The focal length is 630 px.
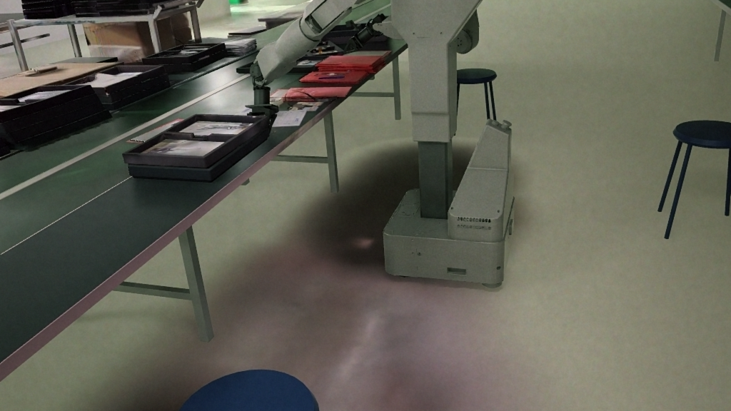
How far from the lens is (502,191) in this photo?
2.493 m

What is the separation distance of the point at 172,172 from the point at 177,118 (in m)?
0.774

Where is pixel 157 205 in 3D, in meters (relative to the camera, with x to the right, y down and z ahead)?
(-0.578, -0.001, 1.759)

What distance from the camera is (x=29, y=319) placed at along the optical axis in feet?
4.148

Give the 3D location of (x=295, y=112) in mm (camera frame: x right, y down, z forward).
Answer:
(-279, -373, 2535)

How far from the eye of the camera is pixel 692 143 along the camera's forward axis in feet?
8.944

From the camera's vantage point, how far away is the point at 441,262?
2.575 m

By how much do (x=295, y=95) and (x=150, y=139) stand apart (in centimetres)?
82.0

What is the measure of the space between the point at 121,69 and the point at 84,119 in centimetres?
75.7

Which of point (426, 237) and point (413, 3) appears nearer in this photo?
point (413, 3)

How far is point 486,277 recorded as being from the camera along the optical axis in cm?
254.1

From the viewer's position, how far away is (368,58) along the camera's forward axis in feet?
10.672

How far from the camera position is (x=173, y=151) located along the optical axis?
198.5 centimetres

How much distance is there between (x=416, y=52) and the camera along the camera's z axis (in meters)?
2.411

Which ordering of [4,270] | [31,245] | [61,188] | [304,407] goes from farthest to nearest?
[61,188] → [31,245] → [4,270] → [304,407]

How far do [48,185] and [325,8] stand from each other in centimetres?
102.4

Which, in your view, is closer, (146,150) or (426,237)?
(146,150)

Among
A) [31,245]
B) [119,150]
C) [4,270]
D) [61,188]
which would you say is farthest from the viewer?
[119,150]

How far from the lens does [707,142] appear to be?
8.818 feet

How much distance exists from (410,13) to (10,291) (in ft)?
5.353

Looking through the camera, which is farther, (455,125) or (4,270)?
(455,125)

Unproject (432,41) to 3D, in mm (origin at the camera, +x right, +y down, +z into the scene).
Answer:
(250, -615, 2376)

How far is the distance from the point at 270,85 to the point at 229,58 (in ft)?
2.768
